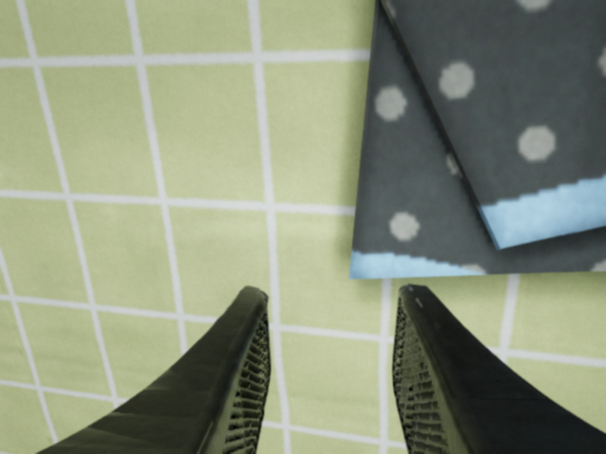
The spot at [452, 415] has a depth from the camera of 7.2 cm.
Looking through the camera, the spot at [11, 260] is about 21.7 cm away.
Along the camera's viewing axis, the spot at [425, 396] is 9.2 cm out.
